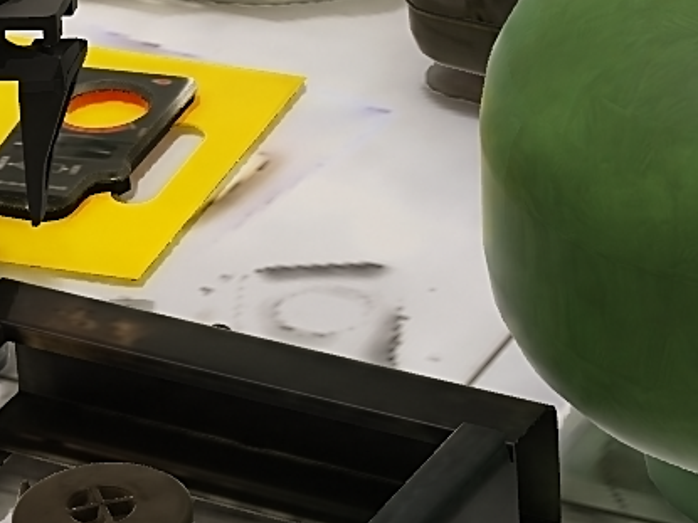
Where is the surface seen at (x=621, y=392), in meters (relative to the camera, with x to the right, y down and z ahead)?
(0.105, 0.051, 1.972)

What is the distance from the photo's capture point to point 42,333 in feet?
6.866

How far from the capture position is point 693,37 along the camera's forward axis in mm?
1952

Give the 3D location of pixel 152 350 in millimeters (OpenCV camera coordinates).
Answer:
(-80, 36, 2075)

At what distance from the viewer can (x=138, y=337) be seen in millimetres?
2085

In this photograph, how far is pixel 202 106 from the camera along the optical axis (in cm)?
240.1

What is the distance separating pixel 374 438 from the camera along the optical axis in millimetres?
2082

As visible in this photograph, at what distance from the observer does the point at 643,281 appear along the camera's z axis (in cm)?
193.7

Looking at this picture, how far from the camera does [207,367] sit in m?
2.061

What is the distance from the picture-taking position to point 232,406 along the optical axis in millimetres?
2112

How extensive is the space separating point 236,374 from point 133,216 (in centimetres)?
27.1

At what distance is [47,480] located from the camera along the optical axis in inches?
78.73

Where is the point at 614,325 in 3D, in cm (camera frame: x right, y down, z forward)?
(10.2, 2.4, 195.6)

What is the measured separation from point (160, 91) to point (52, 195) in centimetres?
10.7
